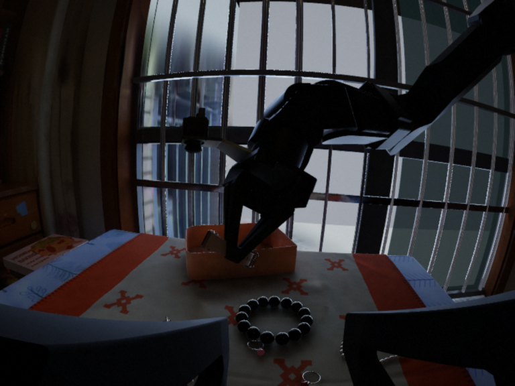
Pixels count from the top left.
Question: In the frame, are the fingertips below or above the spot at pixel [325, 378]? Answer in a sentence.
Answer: In the frame, the fingertips are above the spot at pixel [325, 378].

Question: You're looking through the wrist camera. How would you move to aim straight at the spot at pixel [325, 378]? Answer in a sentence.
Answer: It needs 56 mm to the right and 126 mm down.

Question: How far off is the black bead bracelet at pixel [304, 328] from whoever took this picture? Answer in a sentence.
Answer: That's 259 mm.

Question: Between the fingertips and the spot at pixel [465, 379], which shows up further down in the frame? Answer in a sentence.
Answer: The spot at pixel [465, 379] is further down in the frame.

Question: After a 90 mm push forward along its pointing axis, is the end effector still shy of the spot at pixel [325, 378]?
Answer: Yes.

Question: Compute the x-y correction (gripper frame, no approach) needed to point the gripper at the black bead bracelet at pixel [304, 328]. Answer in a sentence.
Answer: To center the black bead bracelet at pixel [304, 328] on the tool axis, the gripper moves 43 mm to the right and 95 mm down.

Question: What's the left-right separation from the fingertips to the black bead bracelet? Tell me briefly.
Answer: Should be 43 mm to the right.

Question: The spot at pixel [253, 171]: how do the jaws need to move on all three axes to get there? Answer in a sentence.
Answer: You'd move 14 mm to the left, 81 mm up and 199 mm forward.

